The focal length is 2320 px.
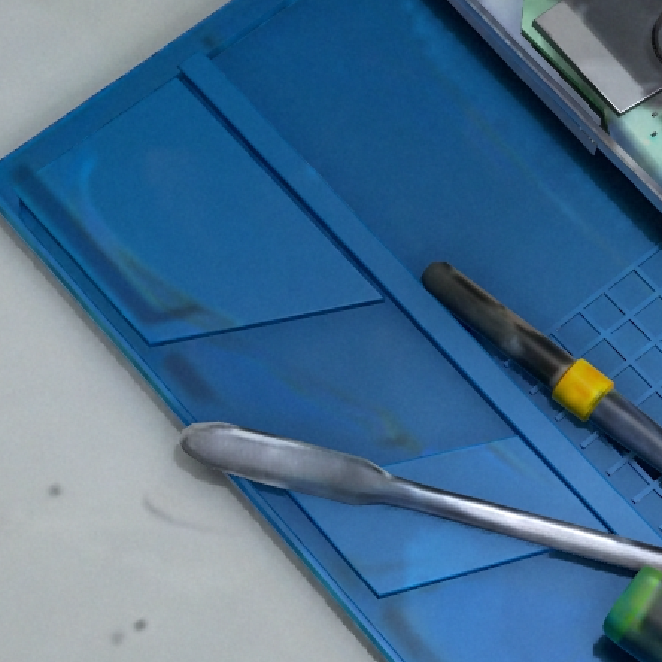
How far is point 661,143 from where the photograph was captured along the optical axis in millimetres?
432

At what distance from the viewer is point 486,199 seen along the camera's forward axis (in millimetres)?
439

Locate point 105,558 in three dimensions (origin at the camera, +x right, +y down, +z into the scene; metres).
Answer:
(-0.040, 0.040, 0.409)

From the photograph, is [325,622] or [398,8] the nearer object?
[325,622]

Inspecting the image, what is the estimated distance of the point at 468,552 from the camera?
409 millimetres

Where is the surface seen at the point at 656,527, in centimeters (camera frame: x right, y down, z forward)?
(5.8, 3.5, 41.5)

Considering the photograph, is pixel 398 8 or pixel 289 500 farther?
pixel 398 8

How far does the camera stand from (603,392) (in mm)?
416

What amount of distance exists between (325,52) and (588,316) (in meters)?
0.073

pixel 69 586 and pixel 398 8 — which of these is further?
pixel 398 8

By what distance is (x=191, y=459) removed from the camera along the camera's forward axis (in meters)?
0.417

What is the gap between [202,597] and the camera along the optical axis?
40.7cm

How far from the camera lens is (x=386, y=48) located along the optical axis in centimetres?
45.0

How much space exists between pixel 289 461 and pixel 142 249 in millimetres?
50

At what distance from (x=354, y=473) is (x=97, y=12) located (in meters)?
0.108

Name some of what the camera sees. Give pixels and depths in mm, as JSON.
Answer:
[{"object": "small screwdriver", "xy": [549, 370], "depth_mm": 419}]

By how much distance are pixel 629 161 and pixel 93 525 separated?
119 millimetres

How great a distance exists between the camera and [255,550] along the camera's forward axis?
411mm
